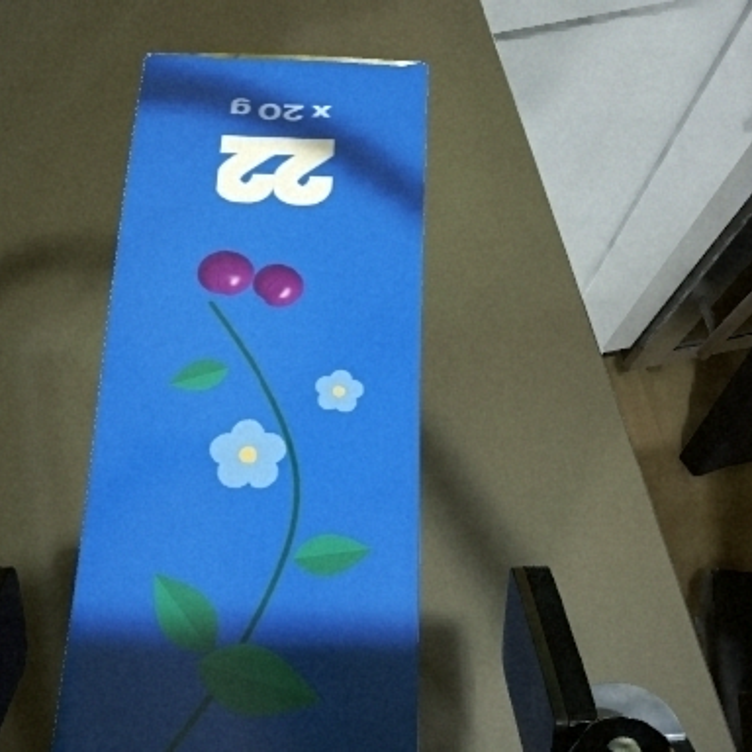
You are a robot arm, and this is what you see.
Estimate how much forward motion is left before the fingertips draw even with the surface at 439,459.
140 mm
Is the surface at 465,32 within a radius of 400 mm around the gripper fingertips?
yes
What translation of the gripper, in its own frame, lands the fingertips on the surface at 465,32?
72 mm to the right, 77 mm up and 268 mm forward
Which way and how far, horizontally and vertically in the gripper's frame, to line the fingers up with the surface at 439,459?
53 mm to the right and 55 mm down
